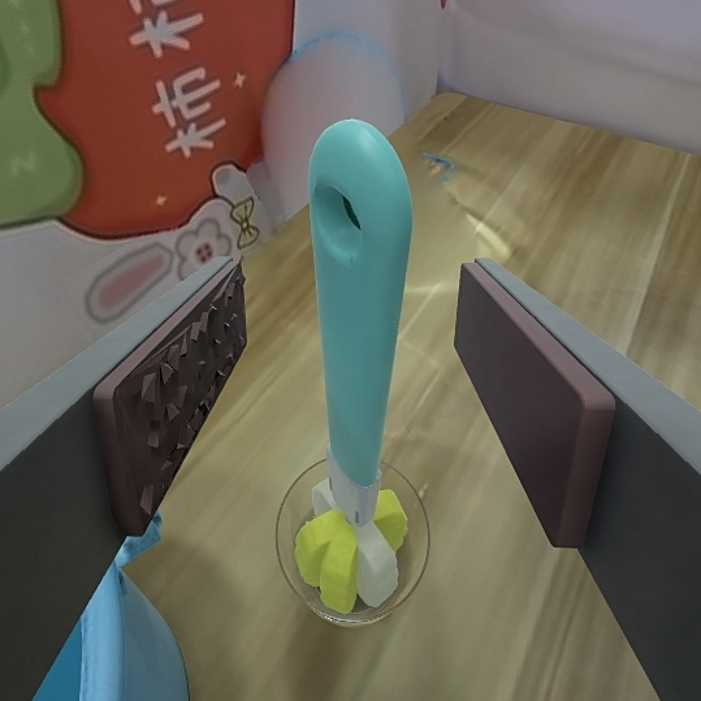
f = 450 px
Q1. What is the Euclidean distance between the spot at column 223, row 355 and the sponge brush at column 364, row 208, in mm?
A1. Approx. 39mm

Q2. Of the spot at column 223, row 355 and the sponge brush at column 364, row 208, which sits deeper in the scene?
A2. The spot at column 223, row 355

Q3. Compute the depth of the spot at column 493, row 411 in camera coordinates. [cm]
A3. Approx. 7cm

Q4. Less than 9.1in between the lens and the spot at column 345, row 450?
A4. Yes

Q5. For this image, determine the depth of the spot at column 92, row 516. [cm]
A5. Approx. 5cm

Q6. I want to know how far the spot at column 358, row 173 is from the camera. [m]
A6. Approx. 0.06m

